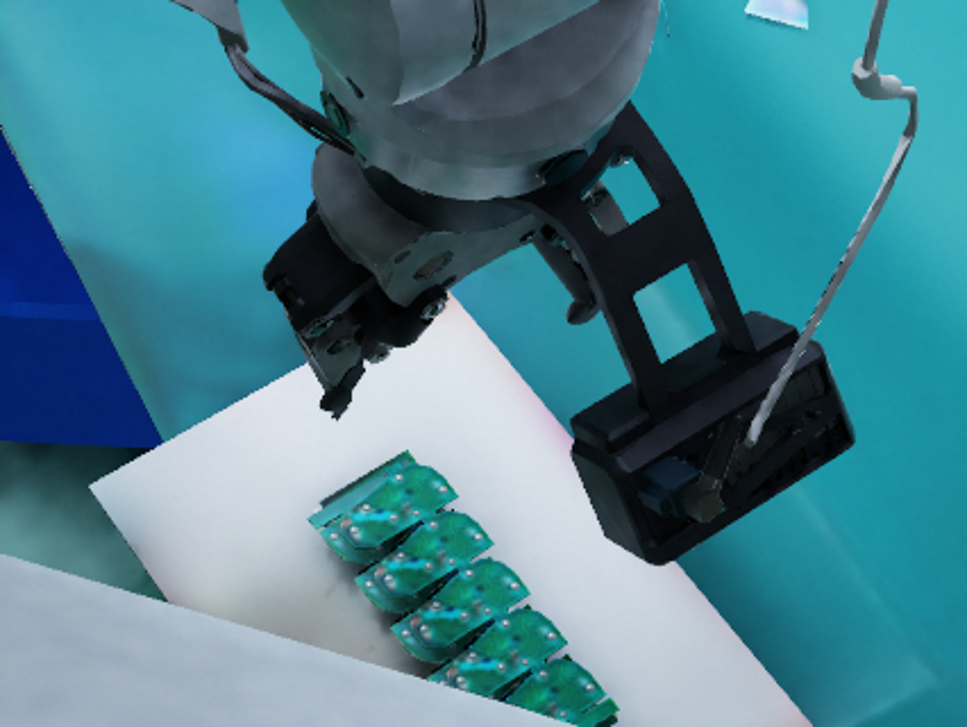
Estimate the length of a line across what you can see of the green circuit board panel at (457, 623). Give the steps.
True size ≈ 3.8 cm
Opposite edges: (424, 648), (519, 577)
Size in the image = √((519 − 424)² + (648 − 577)²) = 119 px
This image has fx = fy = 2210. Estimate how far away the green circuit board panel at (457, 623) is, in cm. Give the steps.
Depth = focal length × true size / size in the image = 2210 × 3.8 / 119 = 70.6 cm
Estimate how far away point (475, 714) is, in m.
0.16
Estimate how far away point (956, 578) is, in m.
0.71
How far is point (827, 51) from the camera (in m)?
0.84
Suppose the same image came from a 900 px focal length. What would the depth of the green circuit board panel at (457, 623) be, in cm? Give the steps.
Depth = focal length × true size / size in the image = 900 × 3.8 / 119 = 28.7 cm
